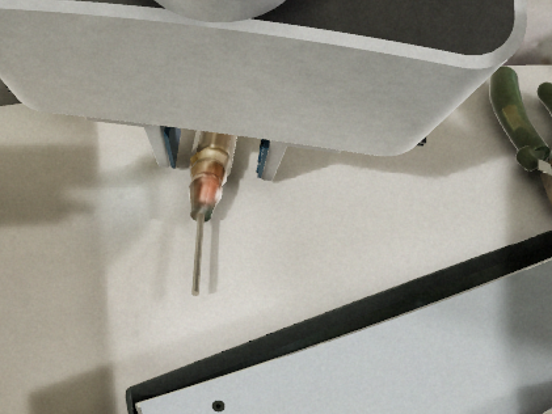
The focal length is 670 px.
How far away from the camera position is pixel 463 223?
35.6 centimetres

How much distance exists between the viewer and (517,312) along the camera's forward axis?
0.283 m

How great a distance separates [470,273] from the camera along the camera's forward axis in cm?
30.4

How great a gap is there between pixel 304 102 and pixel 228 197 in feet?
0.488

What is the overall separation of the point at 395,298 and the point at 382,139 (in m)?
0.087

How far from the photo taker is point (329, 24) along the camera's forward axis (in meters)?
0.159

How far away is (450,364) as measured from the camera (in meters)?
0.259

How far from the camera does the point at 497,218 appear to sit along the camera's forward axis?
1.192 feet

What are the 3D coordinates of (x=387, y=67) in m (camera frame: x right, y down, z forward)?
(0.028, -0.036, 0.167)

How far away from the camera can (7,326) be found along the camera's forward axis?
26.7 cm

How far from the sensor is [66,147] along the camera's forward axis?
1.152 ft

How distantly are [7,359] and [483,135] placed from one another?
0.312 meters

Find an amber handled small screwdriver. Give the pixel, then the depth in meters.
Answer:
(202, 193), 0.317 meters

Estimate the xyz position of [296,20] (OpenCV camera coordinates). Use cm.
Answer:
(0.5, -4.5, 15.9)

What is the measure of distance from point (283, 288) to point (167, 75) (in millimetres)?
143
